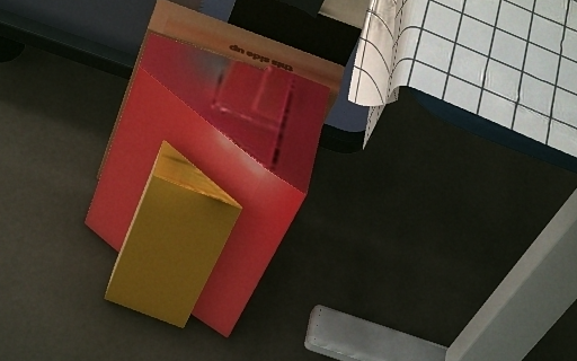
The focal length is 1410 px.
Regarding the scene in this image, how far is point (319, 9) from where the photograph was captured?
1900mm

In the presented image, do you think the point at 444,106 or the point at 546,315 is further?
the point at 546,315

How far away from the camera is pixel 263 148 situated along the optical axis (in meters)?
1.788

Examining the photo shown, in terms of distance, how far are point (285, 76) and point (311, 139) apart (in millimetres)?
105

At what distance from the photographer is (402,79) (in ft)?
4.668

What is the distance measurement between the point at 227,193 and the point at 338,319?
348 mm

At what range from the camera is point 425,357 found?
2.100 meters

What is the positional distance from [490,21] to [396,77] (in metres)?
0.146

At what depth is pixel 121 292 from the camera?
200.0 cm

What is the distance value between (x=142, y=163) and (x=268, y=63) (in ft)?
0.718

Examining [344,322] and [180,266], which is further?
[344,322]

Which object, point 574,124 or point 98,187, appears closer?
point 574,124

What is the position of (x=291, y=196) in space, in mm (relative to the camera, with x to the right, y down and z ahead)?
(4, 21, 1781)

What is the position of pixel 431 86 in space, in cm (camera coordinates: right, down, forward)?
(14.4, -9.5, 142.5)

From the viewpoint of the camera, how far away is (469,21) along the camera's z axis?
1.499 meters

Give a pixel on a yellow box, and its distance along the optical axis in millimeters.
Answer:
(161, 237), 1881 millimeters

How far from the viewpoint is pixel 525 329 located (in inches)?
77.14

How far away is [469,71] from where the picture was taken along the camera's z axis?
1454mm
